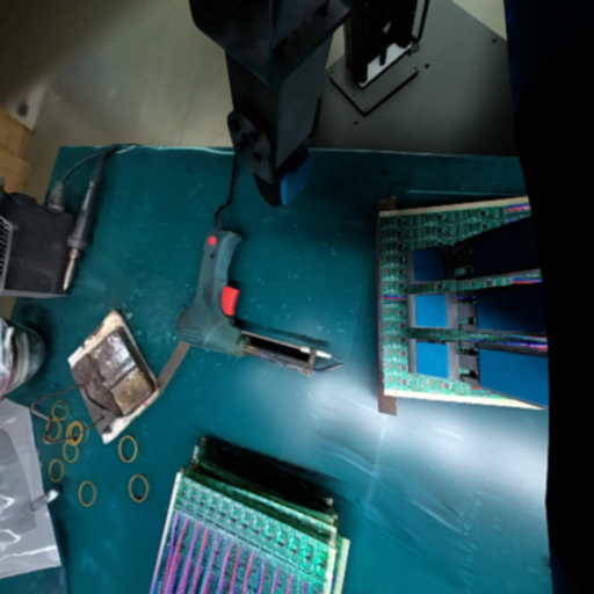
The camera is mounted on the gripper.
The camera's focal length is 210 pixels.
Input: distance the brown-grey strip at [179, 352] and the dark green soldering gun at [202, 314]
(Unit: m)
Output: Roughly 0.085 metres
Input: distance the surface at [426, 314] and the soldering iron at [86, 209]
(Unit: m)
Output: Roughly 0.503 metres
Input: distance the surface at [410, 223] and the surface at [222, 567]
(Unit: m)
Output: Roughly 0.352 metres
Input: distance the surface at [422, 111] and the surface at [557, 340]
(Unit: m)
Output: Roughly 0.791 metres
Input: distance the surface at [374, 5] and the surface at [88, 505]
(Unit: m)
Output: Roughly 1.038 metres
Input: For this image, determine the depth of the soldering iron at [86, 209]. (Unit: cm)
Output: Roughly 34.8 centimetres
